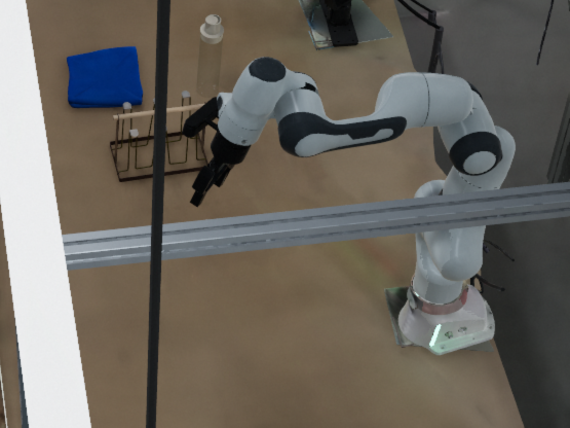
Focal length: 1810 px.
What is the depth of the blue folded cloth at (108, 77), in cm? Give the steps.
Physical span ≈ 18.4 cm
Edges: (69, 81), (139, 75)
Span in the image = √((139 - 69)² + (81 - 75)²) = 70 px
Distance from the camera = focal length × physical span / span in the image = 1810 × 18.4 / 70 = 475.8 cm
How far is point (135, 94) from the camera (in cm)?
464.4
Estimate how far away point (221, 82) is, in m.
4.725
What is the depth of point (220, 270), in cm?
430.5
